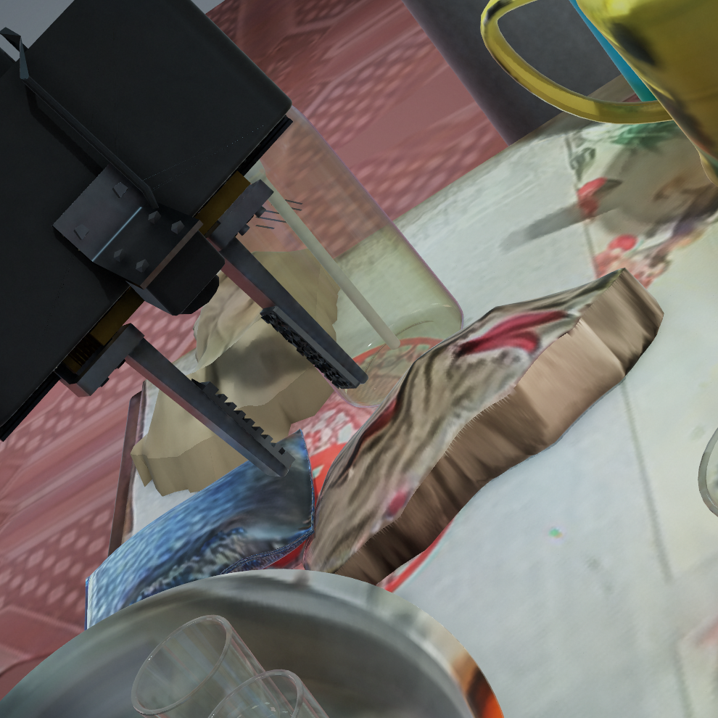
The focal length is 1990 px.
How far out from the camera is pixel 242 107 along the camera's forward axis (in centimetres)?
64.0

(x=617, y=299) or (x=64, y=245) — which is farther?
(x=617, y=299)

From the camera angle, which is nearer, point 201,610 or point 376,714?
point 376,714

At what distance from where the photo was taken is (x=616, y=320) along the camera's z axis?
842 millimetres

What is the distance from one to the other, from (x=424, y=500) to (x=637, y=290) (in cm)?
13.0

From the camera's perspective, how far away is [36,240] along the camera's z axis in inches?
24.48

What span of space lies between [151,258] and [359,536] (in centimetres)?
27.1

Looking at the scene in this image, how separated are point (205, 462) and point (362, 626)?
0.806 feet

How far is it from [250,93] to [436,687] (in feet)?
0.754

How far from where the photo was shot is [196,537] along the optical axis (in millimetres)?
902

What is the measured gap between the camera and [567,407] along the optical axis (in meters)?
0.831

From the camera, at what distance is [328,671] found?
80.4 centimetres

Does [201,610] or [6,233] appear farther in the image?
[201,610]

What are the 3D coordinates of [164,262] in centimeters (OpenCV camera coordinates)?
(-5.8, -2.9, 59.7)

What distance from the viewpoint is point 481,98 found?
125.8cm

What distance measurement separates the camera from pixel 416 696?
2.446 feet

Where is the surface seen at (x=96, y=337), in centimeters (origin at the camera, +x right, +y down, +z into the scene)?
(-8.3, -0.7, 63.0)
